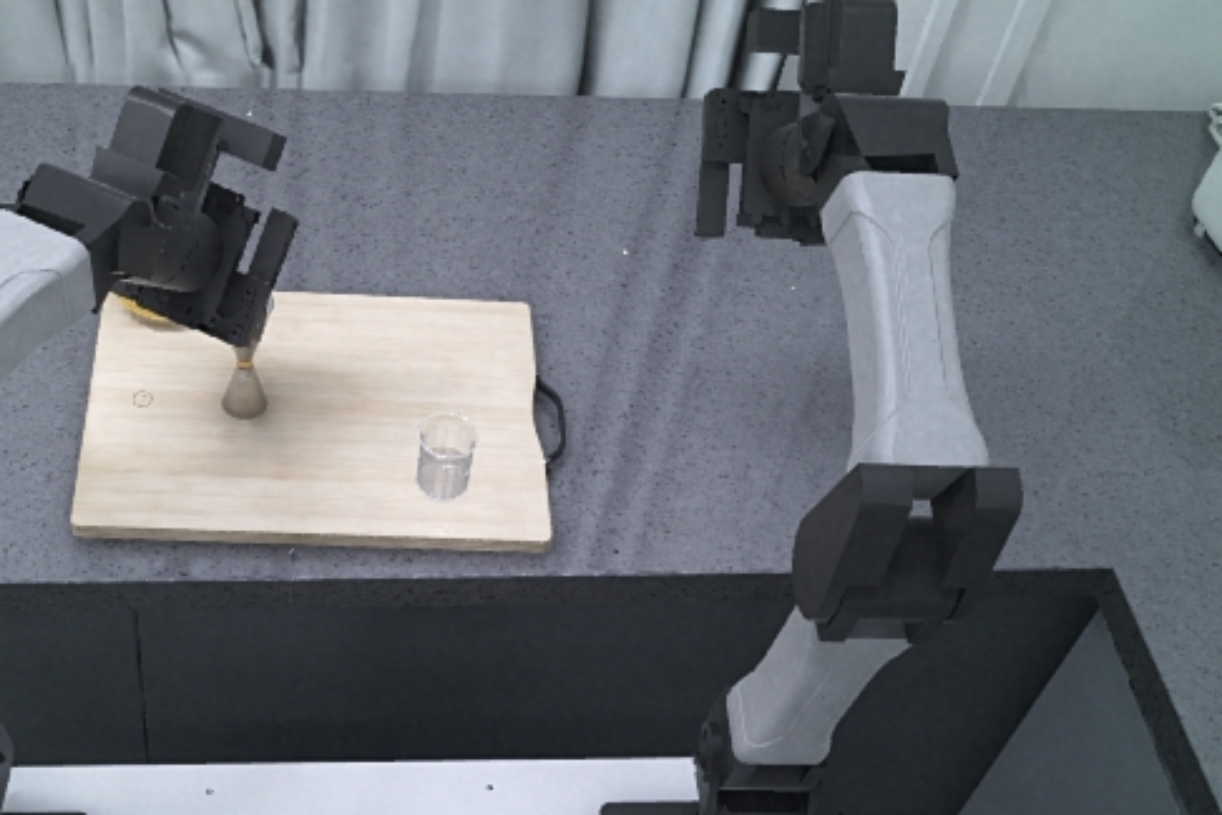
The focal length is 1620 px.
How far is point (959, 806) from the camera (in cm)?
169.6
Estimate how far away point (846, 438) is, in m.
1.409
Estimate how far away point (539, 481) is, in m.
1.322
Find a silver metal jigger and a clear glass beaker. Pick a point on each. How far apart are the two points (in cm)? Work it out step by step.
Silver metal jigger: at (247, 398), depth: about 132.8 cm
Clear glass beaker: at (446, 451), depth: about 130.4 cm
Offset in the image plane: about 16.8 cm
Depth offset = 132.8 - 130.4 = 2.4 cm
Distance = sqrt(offset in the image plane^2 + depth offset^2) = sqrt(16.8^2 + 2.4^2) = 17.0 cm
